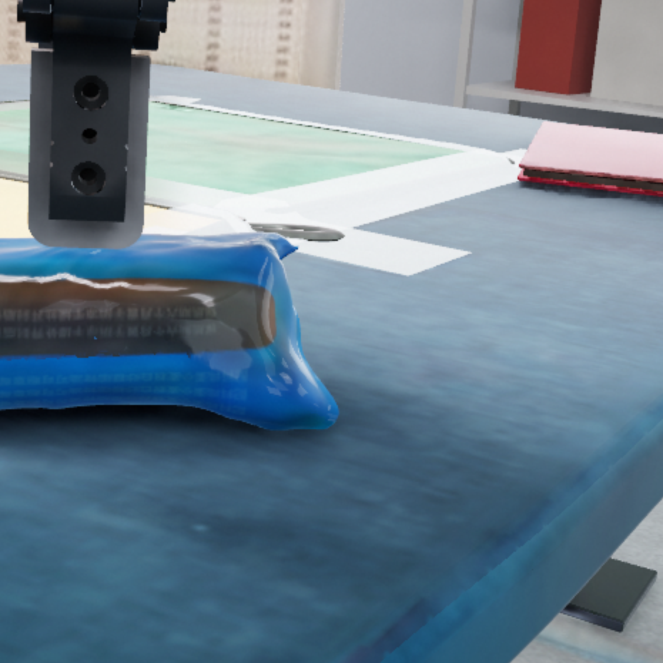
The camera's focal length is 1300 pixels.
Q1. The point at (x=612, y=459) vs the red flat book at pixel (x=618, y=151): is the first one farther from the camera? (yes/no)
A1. No

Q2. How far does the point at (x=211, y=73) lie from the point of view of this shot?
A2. It's roughly 116 cm from the lens.

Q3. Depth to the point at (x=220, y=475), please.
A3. Depth: 28 cm.

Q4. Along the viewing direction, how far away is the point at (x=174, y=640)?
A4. Roughly 21 cm.

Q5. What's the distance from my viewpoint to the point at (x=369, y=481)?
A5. 28 cm.

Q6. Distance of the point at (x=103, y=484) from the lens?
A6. Its depth is about 27 cm.

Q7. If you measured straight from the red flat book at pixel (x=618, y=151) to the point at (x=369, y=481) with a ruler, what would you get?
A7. That's roughly 52 cm.

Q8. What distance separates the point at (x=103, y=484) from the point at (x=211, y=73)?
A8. Somewhere around 93 cm.

